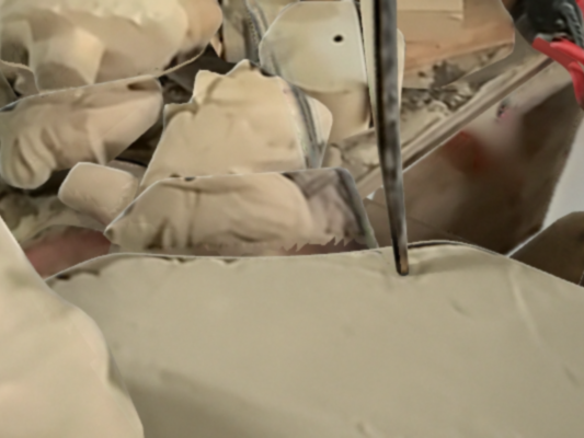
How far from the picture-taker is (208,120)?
16.85 inches

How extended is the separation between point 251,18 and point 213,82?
129mm

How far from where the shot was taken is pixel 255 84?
43.4 cm

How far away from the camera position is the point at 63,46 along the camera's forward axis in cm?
47.2

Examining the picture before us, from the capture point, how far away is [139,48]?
1.553 ft

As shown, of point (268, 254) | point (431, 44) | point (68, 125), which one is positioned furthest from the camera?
point (431, 44)

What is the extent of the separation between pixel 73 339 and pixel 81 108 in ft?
1.03

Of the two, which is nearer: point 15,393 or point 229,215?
point 15,393

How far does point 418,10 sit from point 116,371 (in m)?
0.44

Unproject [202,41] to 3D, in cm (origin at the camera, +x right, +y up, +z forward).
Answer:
(-7.2, 14.3, 49.3)

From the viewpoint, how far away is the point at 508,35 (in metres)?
0.54

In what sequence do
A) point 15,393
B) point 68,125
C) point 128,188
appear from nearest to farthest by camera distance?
1. point 15,393
2. point 128,188
3. point 68,125

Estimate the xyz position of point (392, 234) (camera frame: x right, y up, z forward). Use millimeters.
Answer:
(50, -8, 305)

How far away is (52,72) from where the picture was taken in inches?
18.89

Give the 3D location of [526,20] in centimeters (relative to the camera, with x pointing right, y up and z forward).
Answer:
(20.7, 17.6, 55.0)

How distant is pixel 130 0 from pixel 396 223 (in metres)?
0.30

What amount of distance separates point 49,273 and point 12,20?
22.1 cm

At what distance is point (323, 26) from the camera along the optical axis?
48.2 centimetres

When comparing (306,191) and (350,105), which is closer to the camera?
(306,191)

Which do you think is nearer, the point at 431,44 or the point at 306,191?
the point at 306,191

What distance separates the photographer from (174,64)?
1.644 ft

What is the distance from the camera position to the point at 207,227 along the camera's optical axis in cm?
35.9
